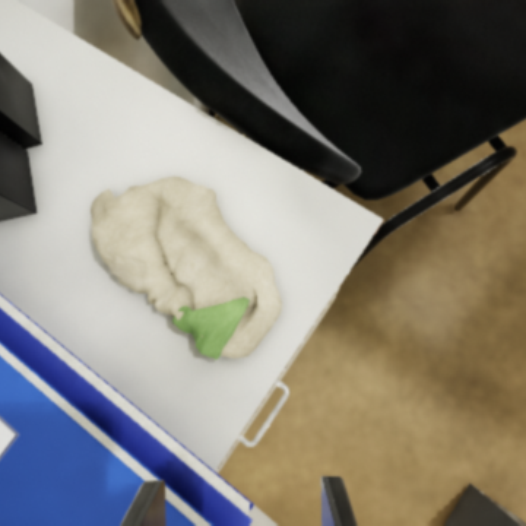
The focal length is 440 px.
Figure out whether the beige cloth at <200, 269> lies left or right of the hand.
left

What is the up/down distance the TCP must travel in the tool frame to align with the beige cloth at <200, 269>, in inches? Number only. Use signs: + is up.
+3.2

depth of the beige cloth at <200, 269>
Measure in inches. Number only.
15.6

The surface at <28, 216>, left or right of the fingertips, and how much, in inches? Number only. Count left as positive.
+9.1

